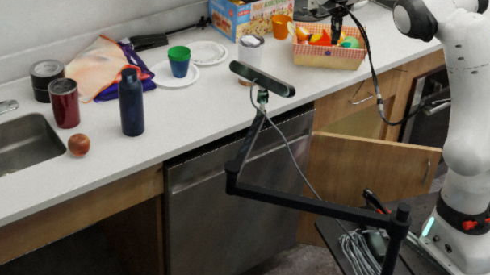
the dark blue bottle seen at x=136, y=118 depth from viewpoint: 5.7 ft
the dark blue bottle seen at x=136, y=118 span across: 0.2 ft
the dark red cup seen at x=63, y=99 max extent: 0.5 ft
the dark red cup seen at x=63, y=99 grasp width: 0.3 ft
